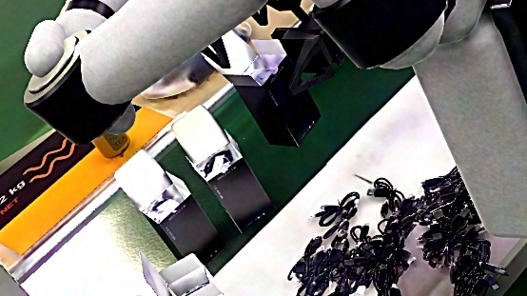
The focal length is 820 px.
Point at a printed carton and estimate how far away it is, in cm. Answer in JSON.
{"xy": [27, 189], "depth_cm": 172.1}
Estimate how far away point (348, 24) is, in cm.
63.6
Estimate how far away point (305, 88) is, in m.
1.16
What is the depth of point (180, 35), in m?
0.65
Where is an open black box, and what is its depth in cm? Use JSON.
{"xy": [293, 128], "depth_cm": 115.9}
